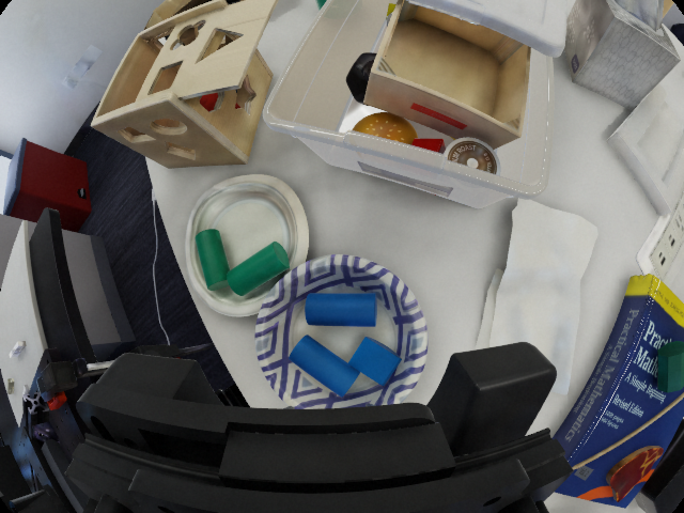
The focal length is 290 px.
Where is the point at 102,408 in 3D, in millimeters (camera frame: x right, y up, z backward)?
(-37, -24, -29)

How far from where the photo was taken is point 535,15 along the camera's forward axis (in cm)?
14.2

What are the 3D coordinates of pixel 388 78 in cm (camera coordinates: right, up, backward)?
(3.4, 13.1, -18.3)

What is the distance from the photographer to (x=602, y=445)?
0.157 m

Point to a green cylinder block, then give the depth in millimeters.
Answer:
(212, 242), 280 millimeters

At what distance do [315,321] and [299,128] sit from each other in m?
0.156

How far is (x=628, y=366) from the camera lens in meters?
0.164

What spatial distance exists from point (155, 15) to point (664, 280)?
78.5 centimetres

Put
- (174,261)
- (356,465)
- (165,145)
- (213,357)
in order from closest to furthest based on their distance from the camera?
(356,465) → (165,145) → (213,357) → (174,261)

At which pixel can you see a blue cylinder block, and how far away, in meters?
(351, 305), 0.238 meters

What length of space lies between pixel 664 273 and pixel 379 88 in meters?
0.399

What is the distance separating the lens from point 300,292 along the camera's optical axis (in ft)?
0.849

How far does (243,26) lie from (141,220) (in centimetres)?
148.2

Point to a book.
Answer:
[635, 333]

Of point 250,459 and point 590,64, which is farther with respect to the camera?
point 590,64

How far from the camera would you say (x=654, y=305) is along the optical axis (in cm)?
16.2

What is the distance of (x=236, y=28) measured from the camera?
0.183 metres

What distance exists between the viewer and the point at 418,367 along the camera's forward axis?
0.701ft

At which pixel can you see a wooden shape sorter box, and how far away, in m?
[140,103], 0.182 m

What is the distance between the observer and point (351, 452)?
30mm
